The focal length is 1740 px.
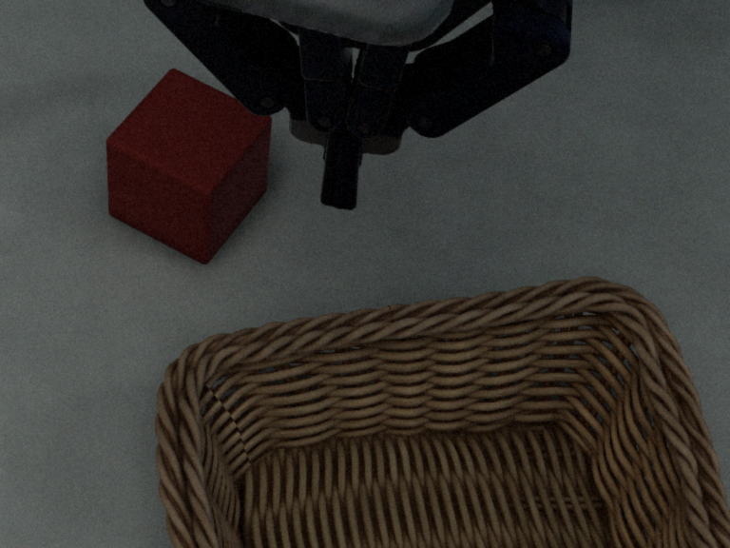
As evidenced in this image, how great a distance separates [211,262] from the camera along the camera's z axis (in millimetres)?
731

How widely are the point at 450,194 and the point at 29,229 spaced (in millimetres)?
182

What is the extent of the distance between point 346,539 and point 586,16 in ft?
1.04

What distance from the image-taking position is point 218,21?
0.52 metres

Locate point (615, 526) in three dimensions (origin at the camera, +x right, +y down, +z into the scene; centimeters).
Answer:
(9.5, 9.6, 66.1)

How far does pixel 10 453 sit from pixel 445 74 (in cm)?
24.2

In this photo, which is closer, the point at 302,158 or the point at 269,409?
the point at 269,409

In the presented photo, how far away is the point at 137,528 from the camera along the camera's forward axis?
0.65 metres

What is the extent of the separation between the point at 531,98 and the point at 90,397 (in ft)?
0.84

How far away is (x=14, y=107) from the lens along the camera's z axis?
30.29 inches

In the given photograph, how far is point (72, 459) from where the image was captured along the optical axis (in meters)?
0.67

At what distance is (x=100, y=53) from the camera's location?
0.79 metres

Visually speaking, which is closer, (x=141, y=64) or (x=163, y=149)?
(x=163, y=149)

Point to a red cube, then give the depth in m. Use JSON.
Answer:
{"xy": [186, 130], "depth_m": 0.707}

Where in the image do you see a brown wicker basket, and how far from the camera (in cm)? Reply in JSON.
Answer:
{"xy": [432, 497], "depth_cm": 65.7}

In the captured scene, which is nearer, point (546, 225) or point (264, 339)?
point (264, 339)

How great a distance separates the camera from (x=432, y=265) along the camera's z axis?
29.17 inches

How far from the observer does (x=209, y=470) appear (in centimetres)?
62.9

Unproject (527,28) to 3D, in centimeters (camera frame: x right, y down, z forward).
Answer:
(4.6, -7.0, 50.0)
